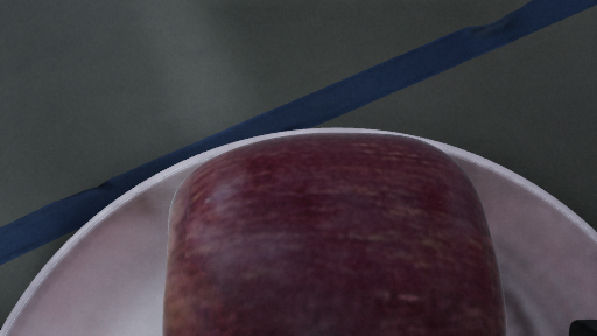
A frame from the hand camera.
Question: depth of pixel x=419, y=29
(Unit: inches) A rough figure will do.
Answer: 7

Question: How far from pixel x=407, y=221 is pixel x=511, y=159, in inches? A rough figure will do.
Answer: 4

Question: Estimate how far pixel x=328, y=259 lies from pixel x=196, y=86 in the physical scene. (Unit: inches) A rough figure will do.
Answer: 4

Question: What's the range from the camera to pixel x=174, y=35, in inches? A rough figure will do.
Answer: 7

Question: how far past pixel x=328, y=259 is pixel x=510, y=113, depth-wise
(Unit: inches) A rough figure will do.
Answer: 3

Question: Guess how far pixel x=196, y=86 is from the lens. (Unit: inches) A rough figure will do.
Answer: 7

